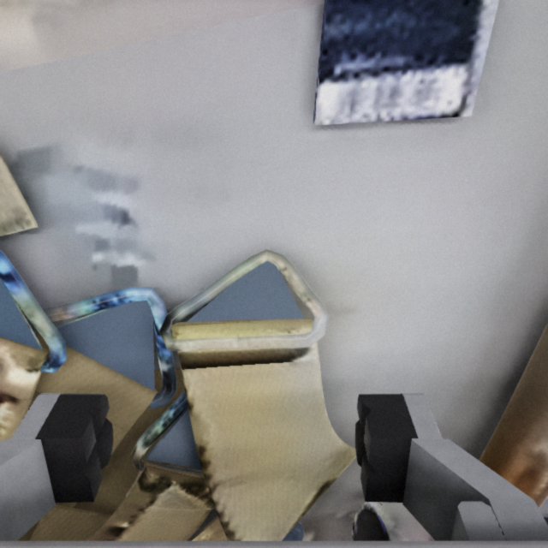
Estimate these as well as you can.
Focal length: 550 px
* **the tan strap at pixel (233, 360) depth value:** 16 centimetres
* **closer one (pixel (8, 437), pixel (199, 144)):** pixel (199, 144)
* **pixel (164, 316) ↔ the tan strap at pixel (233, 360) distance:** 2 centimetres
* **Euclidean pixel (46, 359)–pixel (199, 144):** 7 centimetres
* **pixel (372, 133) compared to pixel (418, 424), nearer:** pixel (418, 424)
